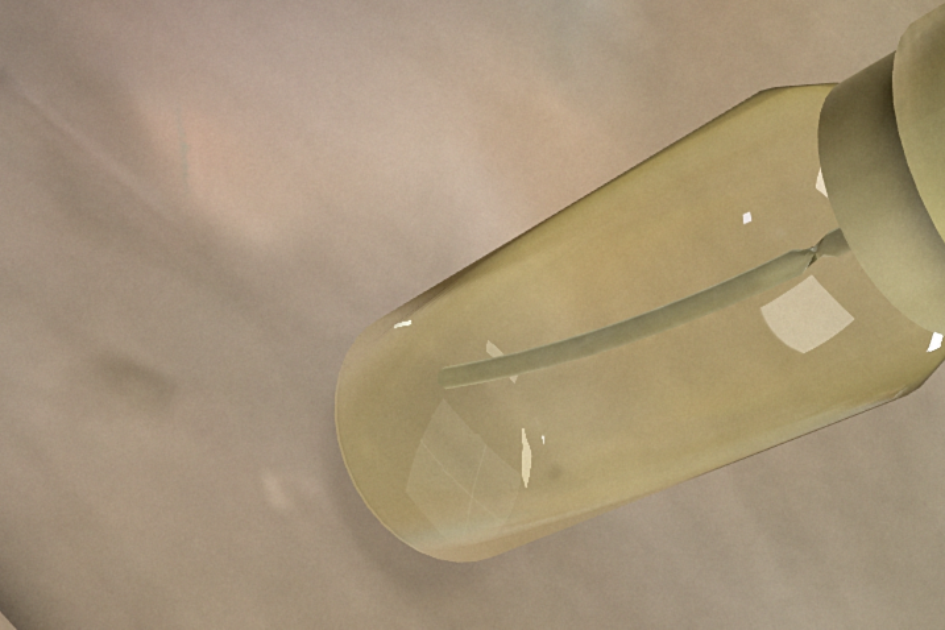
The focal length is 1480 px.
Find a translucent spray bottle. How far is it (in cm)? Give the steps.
Pixel: (581, 314)
Endpoints: (593, 191), (708, 473)
Size in the image = sqrt((708 - 593)**2 + (473 - 191)**2) = 305 px
Actual size ~ 2.9 cm
Depth = focal length * actual size / size in the image = 1480 * 2.9 / 305 = 14.1 cm
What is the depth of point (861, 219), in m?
0.121
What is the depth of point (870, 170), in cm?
12.0
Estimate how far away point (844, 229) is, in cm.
12.2
